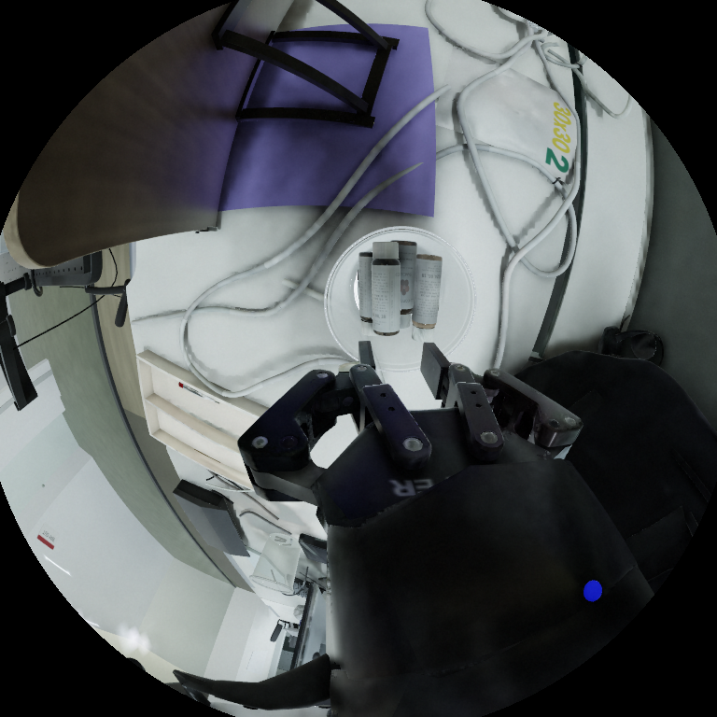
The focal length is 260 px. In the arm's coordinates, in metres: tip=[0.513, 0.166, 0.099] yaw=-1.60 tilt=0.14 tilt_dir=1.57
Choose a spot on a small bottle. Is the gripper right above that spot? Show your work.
Small bottle: at (385, 279)
Where the gripper would land: (393, 331)
Gap right in the picture ≈ -0.009 m
Gap up in the picture ≈ 0.043 m
Picture right, in the arm's axes = (cos(yaw), sin(yaw)) = (cos(-1.60), sin(-1.60)) = (-0.029, -1.000)
Picture up, in the arm's axes = (-sin(yaw), cos(yaw)) = (1.000, -0.029)
Move = gap right × picture right + gap up × picture up = -0.009 × (-0.029, -1.000) + 0.043 × (1.000, -0.029) = (0.043, 0.008) m
New position = tip + move = (0.513, 0.166) + (0.043, 0.008) = (0.556, 0.174) m
Length of the move = √(0.043² + 0.008²) = 0.044 m
Lined up (within 0.02 m)? 0.044 ≥ 0.02, so no
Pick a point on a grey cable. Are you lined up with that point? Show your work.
Grey cable: at (519, 156)
Where the gripper would land: (393, 331)
Gap right in the picture ≈ 0.126 m
Gap up in the picture ≈ 0.186 m
Picture right, in the arm's axes = (cos(yaw), sin(yaw)) = (cos(-1.60), sin(-1.60)) = (-0.029, -1.000)
Picture up, in the arm's axes = (-sin(yaw), cos(yaw)) = (1.000, -0.029)
Move = gap right × picture right + gap up × picture up = 0.126 × (-0.029, -1.000) + 0.186 × (1.000, -0.029) = (0.182, -0.131) m
New position = tip + move = (0.513, 0.166) + (0.182, -0.131) = (0.695, 0.035) m
Length of the move = √(0.182² + (-0.131)²) = 0.224 m
Lined up (within 0.02 m)? 0.224 ≥ 0.02, so no
